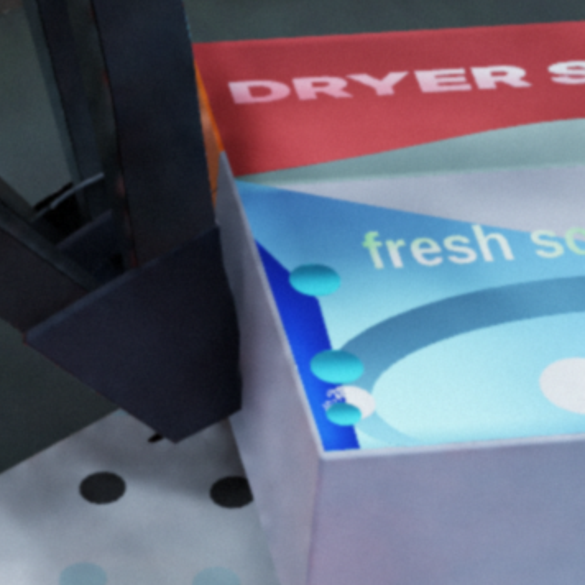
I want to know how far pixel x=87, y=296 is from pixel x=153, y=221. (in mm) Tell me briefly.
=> Best guess: 12 millimeters.
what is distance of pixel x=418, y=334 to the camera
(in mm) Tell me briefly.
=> 536 millimeters from the camera.
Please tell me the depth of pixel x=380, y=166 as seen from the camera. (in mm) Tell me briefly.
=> Roughly 561 millimeters from the viewpoint.
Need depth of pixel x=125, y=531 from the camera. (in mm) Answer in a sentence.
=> I'd say 575 millimeters.
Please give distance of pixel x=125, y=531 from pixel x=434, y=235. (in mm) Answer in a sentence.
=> It comes to 56 millimeters.
